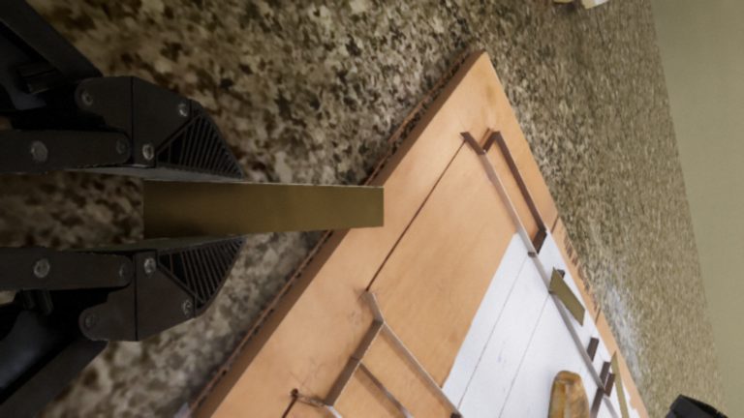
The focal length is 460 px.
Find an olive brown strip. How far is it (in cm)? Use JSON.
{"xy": [174, 217], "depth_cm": 18.7}
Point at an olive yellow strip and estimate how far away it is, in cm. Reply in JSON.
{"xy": [624, 404], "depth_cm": 66.8}
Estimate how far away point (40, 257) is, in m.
0.093
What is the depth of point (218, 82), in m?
0.259
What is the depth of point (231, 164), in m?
0.182
